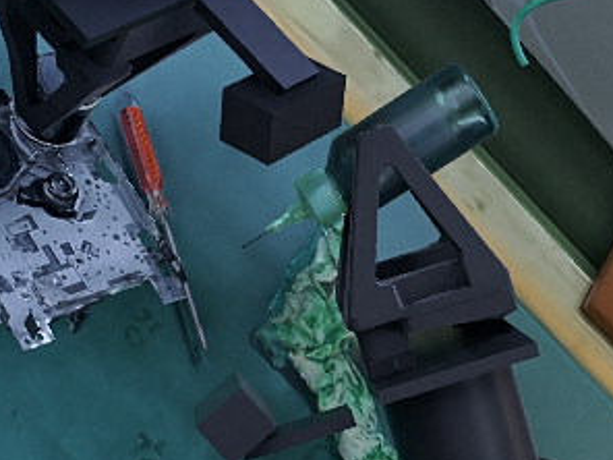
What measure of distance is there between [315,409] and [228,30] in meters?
0.277

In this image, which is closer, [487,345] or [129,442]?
[487,345]

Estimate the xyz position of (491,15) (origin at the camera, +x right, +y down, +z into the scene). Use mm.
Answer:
(111, -128, 1007)

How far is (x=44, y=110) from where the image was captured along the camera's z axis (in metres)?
0.688

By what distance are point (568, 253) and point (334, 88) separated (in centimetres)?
39.7

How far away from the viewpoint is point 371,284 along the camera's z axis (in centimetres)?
66.6

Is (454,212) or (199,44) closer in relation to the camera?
(454,212)

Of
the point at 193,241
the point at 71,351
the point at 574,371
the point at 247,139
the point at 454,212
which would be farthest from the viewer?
the point at 574,371

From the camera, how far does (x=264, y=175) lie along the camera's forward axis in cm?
86.6

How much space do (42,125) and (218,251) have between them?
0.165 metres

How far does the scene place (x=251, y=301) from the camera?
2.761 feet

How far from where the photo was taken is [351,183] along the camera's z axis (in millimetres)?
684

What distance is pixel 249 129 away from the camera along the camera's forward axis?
2.013 feet

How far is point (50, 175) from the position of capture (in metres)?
0.709

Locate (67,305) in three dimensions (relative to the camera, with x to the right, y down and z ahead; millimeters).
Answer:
(-96, 30, 685)

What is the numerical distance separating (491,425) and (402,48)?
1.085 ft

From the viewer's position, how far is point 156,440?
0.791 meters
